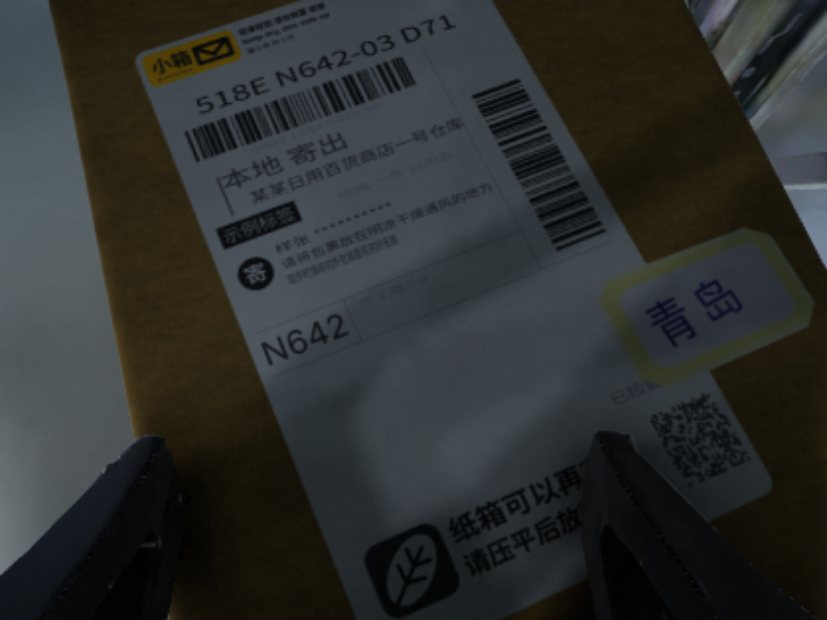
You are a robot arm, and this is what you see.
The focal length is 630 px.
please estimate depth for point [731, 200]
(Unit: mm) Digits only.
123
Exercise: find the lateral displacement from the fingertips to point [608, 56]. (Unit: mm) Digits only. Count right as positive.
48
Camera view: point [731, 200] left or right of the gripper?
right
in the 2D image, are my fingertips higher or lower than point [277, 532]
higher
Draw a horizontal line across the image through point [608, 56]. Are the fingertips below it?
yes
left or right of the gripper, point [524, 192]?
right
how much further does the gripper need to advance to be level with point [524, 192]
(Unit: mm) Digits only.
49
